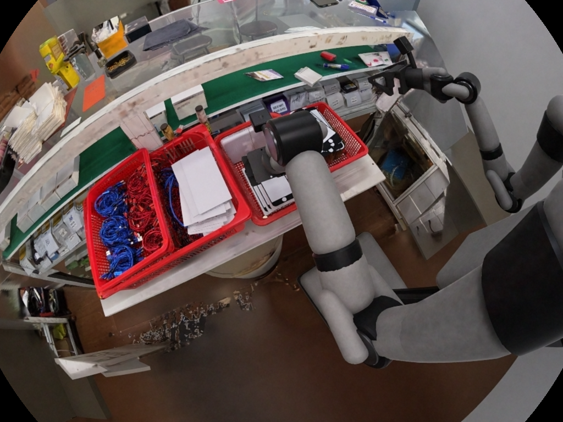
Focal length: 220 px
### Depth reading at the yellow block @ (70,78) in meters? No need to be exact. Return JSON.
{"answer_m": 0.38}

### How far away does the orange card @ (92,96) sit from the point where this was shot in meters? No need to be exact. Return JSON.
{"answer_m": 0.37}

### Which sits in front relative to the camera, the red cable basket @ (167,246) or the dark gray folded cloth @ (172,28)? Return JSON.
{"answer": "red cable basket"}

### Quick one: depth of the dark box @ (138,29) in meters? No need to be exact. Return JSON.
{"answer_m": 0.45}

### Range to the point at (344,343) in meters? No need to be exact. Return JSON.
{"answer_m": 0.23}

